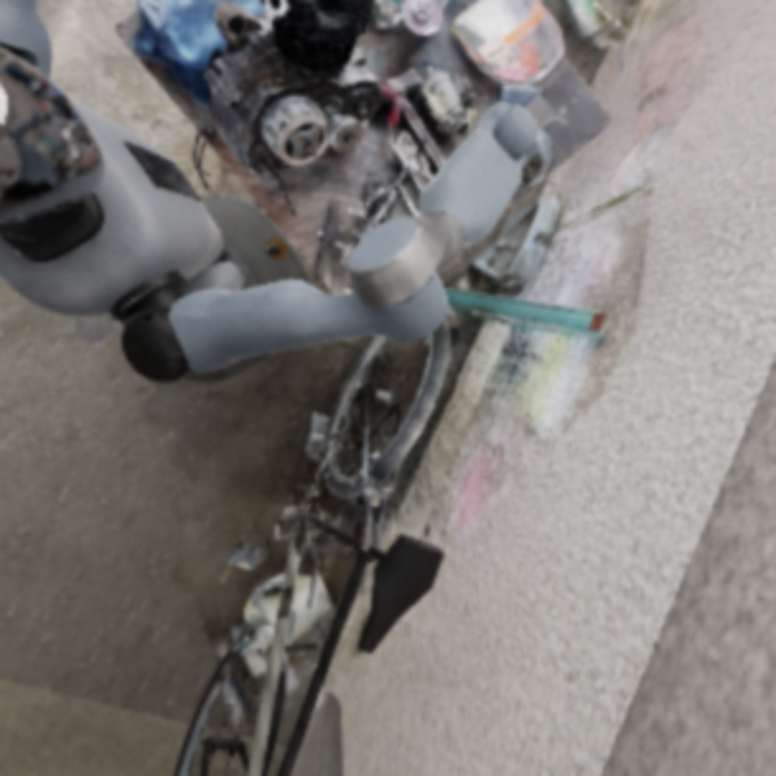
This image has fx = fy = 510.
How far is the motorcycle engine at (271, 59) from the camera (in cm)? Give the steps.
True size ≈ 28.6 cm
Edge pixels: (216, 59), (368, 59)
Size in the image = 368 − 216 = 152 px
Depth = focal length × true size / size in the image = 510 × 28.6 / 152 = 96.0 cm
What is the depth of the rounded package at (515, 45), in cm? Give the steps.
True size ≈ 22.7 cm
Edge pixels: (479, 0), (541, 77)
Size in the image = √((541 − 479)² + (77 − 0)²) = 99 px
Depth = focal length × true size / size in the image = 510 × 22.7 / 99 = 116.9 cm
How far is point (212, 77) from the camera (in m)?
0.939
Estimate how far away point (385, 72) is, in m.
1.209
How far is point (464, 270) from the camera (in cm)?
204.4
